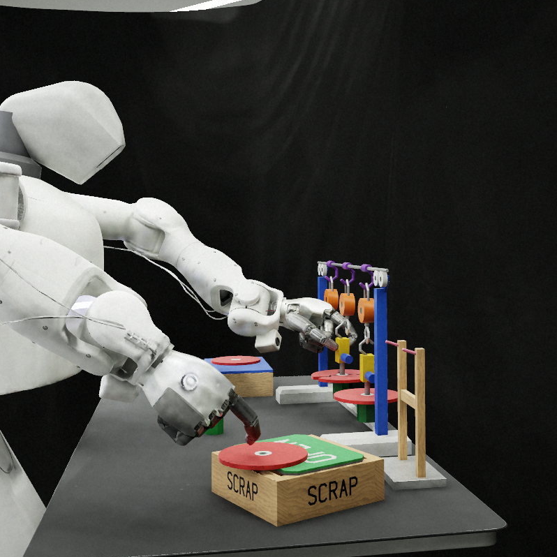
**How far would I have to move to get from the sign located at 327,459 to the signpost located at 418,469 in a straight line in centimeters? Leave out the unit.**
16.4

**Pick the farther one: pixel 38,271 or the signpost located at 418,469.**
signpost located at 418,469

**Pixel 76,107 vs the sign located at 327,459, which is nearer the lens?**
sign located at 327,459

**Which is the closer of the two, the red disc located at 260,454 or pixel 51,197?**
red disc located at 260,454

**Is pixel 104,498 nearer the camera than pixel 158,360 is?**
no

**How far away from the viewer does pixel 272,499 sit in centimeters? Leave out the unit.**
104.5

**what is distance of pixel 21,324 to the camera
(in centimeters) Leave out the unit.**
97.5

